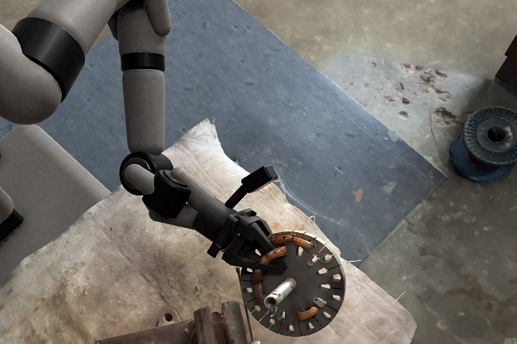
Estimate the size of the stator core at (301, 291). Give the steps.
Real size ≈ 15.2 cm
Edge pixels: (254, 244), (331, 321)
Size in the image = sqrt((331 - 254)^2 + (321 - 244)^2) = 109 px
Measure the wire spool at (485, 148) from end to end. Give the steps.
Real size ≈ 18.0 cm
Edge pixels: (466, 175), (514, 111)
Size in the image = sqrt((514 - 466)^2 + (175 - 111)^2) = 80 px
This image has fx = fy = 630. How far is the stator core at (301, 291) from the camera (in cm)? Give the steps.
Distance from the camera = focal length * real size / size in the image = 630 * 15.2 / 109 = 87.9 cm
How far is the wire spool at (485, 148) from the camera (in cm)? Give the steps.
Distance from the camera = focal length * real size / size in the image = 630 * 18.0 / 80 = 141.8 cm
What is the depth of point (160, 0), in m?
0.872
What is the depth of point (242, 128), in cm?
152.6
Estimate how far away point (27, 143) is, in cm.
130.2
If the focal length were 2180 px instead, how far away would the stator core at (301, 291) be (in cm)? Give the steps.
Distance from the camera = focal length * real size / size in the image = 2180 * 15.2 / 109 = 304.0 cm
